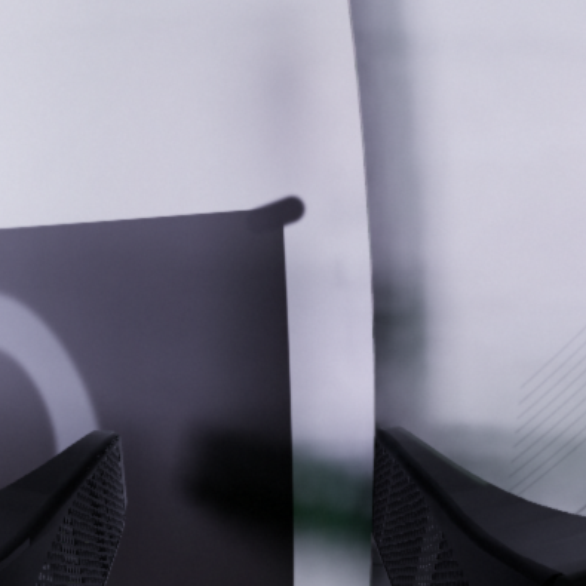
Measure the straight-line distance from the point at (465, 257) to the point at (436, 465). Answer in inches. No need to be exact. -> Taking depth into account, the point at (465, 257) and the point at (436, 465) are 2in apart.
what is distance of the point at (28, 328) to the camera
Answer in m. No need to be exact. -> Relative to the camera, the point at (28, 328) sits at a depth of 0.14m.
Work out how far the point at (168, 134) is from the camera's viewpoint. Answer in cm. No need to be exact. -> The estimated depth of the point at (168, 134) from the camera is 12cm.
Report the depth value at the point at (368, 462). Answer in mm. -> Relative to the camera, the point at (368, 462) sits at a depth of 111mm.
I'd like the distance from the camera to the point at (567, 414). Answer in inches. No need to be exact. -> The point at (567, 414) has a depth from the camera of 4in.
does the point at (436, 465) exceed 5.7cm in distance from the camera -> yes
